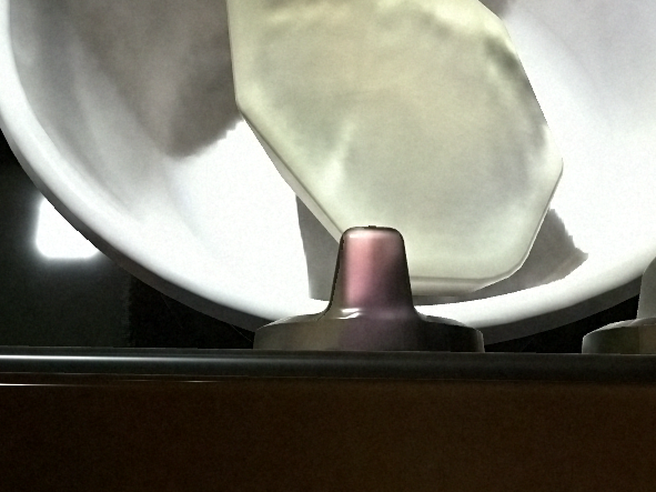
Camera distance of the point at x=534, y=137? A rough figure will do.
42 centimeters.

What's the distance between the off-white block at x=386, y=56 and the point at x=131, y=460? A rough figure will do.
28 centimeters.

How far does the off-white block at x=386, y=56 lie from the point of view of this shot? A rough figure will do.
43 centimeters.

I want to know how far the point at x=193, y=222 is from the camera. A rough figure will do.
49 centimeters.

